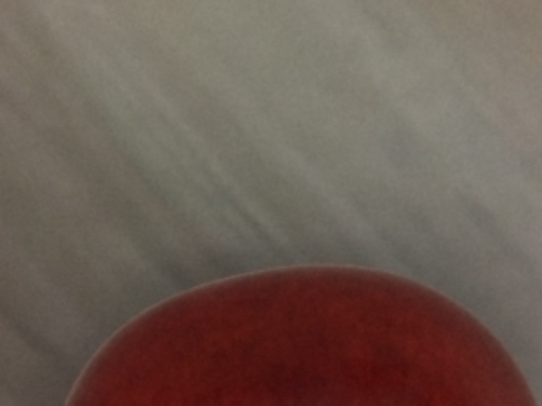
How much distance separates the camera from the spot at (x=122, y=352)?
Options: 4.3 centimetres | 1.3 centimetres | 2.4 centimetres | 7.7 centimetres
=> 7.7 centimetres
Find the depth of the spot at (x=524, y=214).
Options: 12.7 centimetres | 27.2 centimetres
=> 12.7 centimetres
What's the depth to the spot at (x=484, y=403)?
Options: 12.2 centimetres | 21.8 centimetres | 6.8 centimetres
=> 6.8 centimetres
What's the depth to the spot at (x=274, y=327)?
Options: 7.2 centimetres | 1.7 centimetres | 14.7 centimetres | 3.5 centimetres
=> 7.2 centimetres
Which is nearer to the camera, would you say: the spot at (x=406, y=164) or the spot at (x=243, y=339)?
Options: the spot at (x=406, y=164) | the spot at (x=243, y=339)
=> the spot at (x=243, y=339)
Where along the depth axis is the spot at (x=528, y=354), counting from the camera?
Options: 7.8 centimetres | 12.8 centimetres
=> 12.8 centimetres
